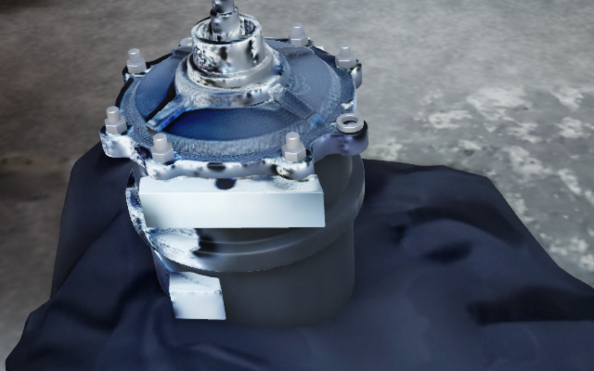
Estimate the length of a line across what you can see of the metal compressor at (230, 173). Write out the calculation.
Real size ≈ 17.4 cm
Edges: (215, 318), (247, 14)
Size in the image = √((247 - 215)² + (318 - 14)²) = 306 px
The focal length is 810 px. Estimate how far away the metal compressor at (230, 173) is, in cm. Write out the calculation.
Distance = focal length · real size / size in the image = 810 · 17.4 / 306 = 46.1 cm
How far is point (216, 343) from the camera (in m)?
0.46
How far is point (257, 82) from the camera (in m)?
0.44
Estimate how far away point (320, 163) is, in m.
0.44
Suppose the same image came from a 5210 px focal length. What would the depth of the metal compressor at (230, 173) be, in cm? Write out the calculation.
Distance = focal length · real size / size in the image = 5210 · 17.4 / 306 = 296.3 cm
